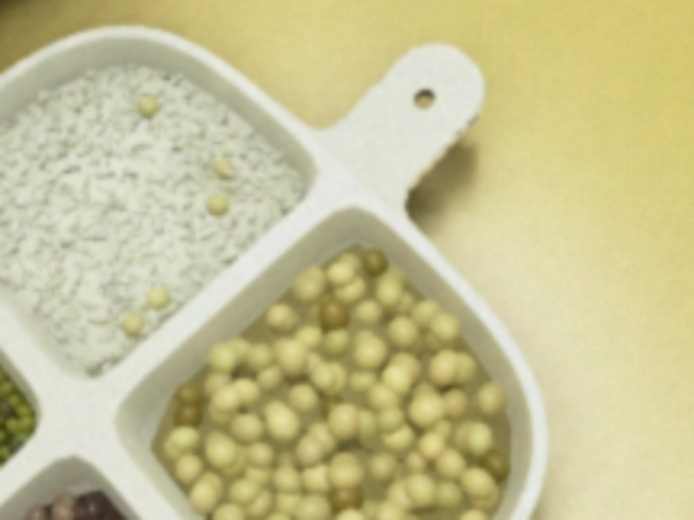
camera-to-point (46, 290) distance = 26 cm
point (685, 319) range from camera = 25 cm
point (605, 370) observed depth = 25 cm
